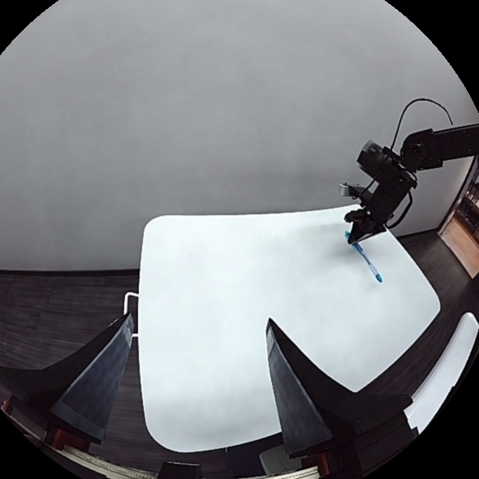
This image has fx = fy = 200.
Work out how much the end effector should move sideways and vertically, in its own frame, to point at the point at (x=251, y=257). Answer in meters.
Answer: right: 0.076 meters / down: 0.101 meters
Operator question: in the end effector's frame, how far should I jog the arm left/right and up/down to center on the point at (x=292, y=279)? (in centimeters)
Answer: right: 14.9 centimeters / down: 12.4 centimeters
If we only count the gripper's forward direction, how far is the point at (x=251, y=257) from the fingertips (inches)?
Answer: 9.9 inches
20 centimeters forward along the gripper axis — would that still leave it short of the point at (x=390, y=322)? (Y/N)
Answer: N
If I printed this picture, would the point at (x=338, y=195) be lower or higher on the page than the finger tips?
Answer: higher
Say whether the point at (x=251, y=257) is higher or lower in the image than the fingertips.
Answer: higher
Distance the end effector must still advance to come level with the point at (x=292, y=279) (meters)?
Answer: 0.204 meters
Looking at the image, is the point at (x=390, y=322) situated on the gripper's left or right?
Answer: right
